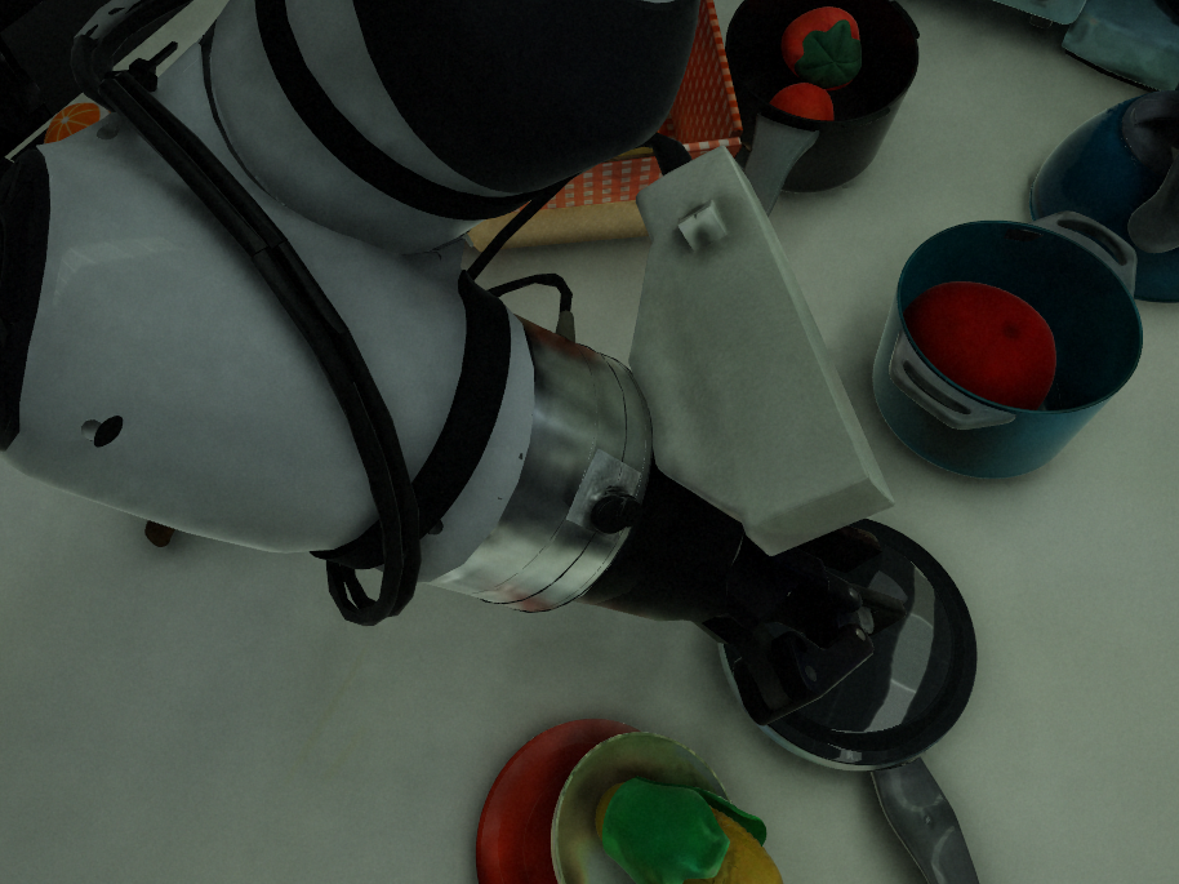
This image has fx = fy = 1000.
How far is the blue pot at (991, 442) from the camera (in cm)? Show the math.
True size ≈ 13.1 cm
Edge pixels: (997, 220), (1016, 476)
Apparent size = √((1016 - 997)² + (476 - 220)²) = 257 px
Distance = focal length · true size / apparent size = 1000 · 13.1 / 257 = 51.0 cm
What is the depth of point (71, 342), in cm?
20.8
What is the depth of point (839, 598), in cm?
38.1
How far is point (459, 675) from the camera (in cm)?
47.7
